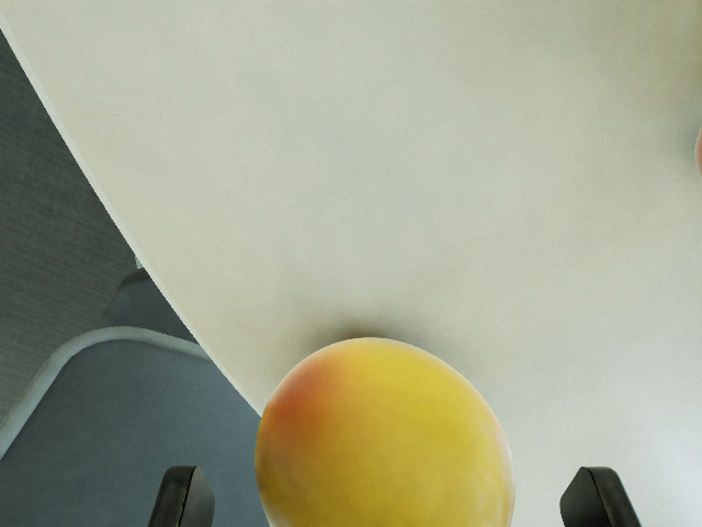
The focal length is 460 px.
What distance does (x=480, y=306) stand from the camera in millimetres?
118

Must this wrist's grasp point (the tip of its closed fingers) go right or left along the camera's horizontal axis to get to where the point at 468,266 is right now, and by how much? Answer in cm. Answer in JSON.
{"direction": "right", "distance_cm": 1.9}

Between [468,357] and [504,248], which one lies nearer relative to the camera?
[504,248]

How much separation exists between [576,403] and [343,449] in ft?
0.308

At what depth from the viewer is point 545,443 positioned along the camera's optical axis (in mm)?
160

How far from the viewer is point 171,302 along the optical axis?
0.118 meters

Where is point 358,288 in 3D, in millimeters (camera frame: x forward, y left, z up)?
(114, -2, -6)

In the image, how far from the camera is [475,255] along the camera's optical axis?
107 mm

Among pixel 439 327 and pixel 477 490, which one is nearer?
pixel 477 490

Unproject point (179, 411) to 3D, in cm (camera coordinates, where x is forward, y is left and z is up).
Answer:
(55.9, 21.1, -18.1)

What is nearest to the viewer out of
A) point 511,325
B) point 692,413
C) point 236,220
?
point 236,220

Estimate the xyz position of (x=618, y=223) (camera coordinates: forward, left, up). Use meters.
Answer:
(0.101, -0.059, 0.009)

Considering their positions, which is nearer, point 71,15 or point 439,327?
point 71,15

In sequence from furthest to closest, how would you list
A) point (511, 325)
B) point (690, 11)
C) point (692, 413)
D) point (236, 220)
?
point (692, 413)
point (511, 325)
point (236, 220)
point (690, 11)

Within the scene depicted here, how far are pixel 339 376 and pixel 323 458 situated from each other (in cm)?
1.7

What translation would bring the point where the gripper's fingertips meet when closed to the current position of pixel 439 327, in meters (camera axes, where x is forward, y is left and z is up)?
(0.004, -0.015, 0.027)

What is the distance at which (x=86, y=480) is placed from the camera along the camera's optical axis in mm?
451

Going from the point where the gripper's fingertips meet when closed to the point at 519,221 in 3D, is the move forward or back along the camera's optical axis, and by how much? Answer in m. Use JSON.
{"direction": "back", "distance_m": 0.017}

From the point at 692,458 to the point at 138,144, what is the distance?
206 mm

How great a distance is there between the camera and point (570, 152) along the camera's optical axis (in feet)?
0.297

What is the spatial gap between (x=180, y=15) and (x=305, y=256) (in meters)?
0.054

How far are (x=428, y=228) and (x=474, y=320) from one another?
0.033m

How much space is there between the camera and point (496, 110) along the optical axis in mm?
85

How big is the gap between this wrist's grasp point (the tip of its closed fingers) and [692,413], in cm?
10.6

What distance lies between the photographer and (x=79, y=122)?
87 mm

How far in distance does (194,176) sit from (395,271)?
0.050 metres

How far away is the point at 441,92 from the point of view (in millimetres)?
83
